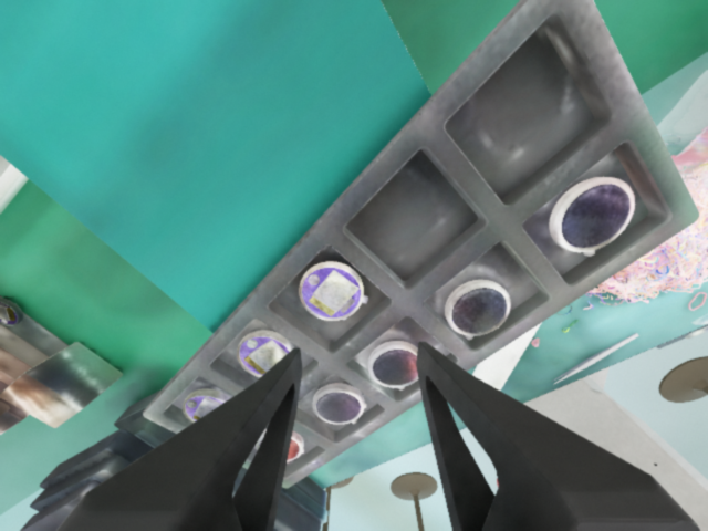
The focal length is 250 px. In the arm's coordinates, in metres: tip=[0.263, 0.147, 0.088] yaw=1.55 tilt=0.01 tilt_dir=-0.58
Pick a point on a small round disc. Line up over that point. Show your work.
Small round disc: pixel (334, 281)
Where the gripper would land: (358, 290)
Offset right in the picture: about -0.015 m
Offset up in the picture: about 0.007 m
Picture right, in the arm's axes = (cos(yaw), sin(yaw)) = (cos(1.55), sin(1.55)) = (0.021, 1.000)
Picture up, in the arm's axes = (-sin(yaw), cos(yaw)) = (-1.000, 0.021)
Move = offset right * picture right + offset up * picture up = -0.015 * (0.021, 1.000) + 0.007 * (-1.000, 0.021) = (-0.007, -0.015) m
New position = tip + move = (0.263, 0.147) + (-0.007, -0.015) = (0.256, 0.132) m
Distance to move = sqrt((-0.007)^2 + (-0.015)^2) = 0.017 m
Lined up before the move (within 0.02 m)? 0.017 < 0.02, so yes
